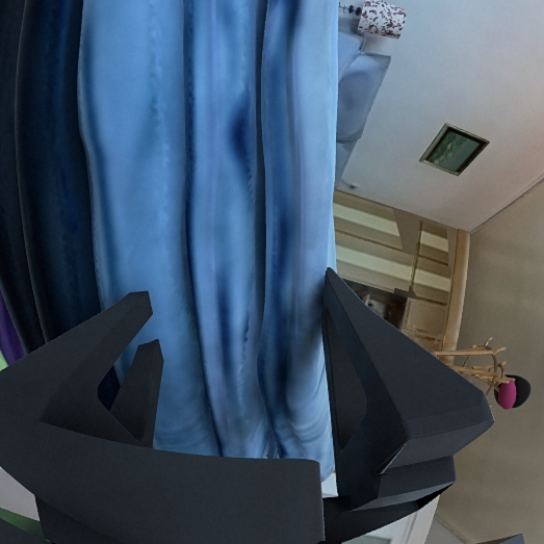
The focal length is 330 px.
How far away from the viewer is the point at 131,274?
0.317 ft

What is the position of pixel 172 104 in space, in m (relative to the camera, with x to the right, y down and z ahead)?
(-0.029, -0.047, 0.081)

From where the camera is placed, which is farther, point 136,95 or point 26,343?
point 26,343

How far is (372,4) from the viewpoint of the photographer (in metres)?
1.249

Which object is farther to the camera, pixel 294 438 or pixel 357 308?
pixel 294 438

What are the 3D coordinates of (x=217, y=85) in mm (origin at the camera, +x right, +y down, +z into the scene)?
(-15, -52, 80)

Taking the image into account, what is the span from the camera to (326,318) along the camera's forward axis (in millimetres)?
112

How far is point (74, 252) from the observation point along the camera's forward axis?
0.090m

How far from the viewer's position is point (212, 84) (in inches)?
3.21

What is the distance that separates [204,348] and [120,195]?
0.062m

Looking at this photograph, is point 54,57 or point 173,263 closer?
point 54,57

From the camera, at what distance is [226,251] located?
0.330 ft

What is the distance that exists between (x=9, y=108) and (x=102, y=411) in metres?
0.094

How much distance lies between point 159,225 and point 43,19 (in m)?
0.072

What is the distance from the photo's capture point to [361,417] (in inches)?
3.79

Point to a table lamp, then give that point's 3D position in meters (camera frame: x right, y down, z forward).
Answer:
(387, 16), at (0.620, -1.321, 1.269)

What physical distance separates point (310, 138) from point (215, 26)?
44mm

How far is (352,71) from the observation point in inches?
64.83
